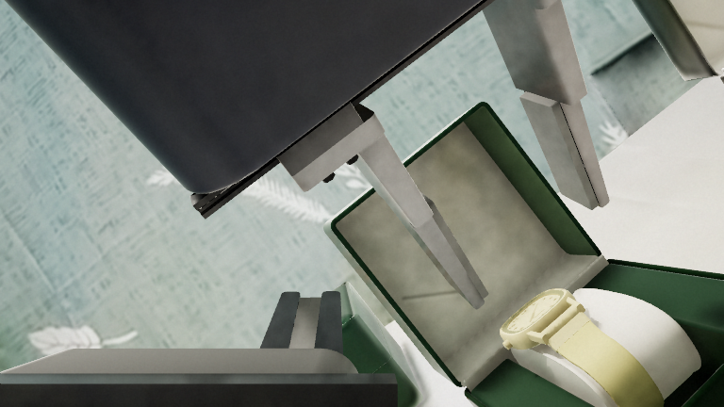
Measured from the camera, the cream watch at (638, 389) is 20.4 cm away.
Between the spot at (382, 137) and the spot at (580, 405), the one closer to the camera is the spot at (382, 137).
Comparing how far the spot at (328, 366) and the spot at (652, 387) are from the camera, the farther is the spot at (652, 387).
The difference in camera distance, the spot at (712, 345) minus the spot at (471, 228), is -10.6 cm.
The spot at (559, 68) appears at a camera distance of 16.6 cm.
